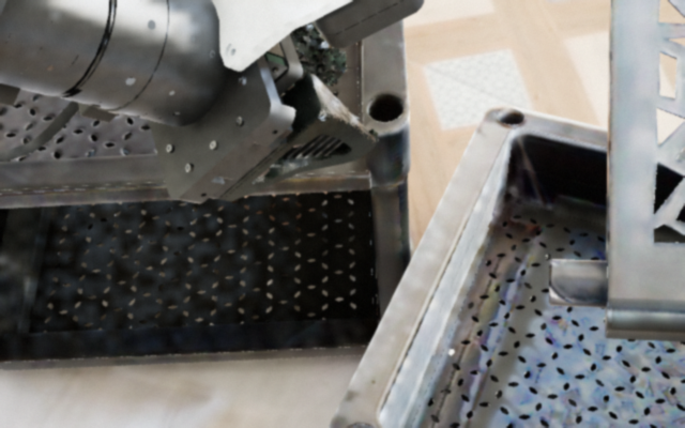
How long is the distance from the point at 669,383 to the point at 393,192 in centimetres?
24.0

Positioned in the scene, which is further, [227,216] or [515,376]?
[227,216]

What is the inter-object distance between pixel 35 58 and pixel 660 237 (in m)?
0.589

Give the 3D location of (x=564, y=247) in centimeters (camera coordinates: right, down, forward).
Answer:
(17.4, 2.6, 80.1)

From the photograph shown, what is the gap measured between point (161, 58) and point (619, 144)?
199mm

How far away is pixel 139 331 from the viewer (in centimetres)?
81.9

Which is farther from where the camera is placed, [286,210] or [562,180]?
[286,210]

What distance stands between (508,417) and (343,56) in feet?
1.008

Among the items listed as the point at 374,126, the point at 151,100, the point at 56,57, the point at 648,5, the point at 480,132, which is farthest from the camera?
the point at 480,132

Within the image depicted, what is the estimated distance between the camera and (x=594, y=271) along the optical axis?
16.76 inches

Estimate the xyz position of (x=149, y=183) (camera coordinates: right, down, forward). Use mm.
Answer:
(-119, -19, 630)

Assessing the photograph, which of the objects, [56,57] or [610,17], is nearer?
[56,57]

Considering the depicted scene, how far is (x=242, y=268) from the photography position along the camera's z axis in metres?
0.892

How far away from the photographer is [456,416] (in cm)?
68.2

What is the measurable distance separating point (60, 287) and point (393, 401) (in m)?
0.389

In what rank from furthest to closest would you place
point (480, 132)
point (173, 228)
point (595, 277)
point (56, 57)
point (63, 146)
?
point (173, 228), point (480, 132), point (63, 146), point (595, 277), point (56, 57)

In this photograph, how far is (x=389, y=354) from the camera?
0.629 m

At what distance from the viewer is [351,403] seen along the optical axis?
60.2cm

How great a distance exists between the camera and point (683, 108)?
44.1cm

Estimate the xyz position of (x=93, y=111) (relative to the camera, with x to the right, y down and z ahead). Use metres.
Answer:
(-0.099, -0.041, 0.405)

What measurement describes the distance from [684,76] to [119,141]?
0.396 meters

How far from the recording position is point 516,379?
70.5 cm

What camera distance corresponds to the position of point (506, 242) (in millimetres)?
805
